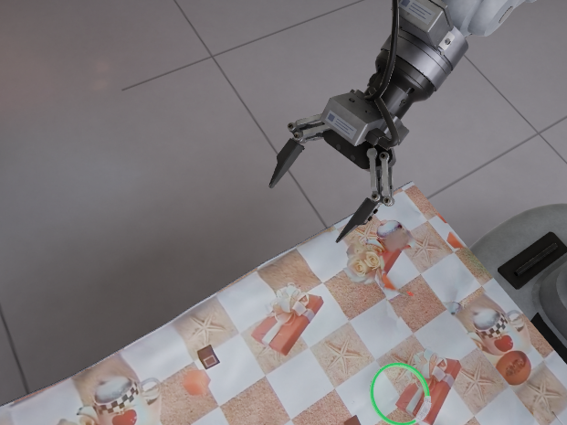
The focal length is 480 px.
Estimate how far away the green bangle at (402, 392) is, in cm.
64.3
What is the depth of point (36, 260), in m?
1.20
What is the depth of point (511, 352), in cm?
68.1
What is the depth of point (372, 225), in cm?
75.4
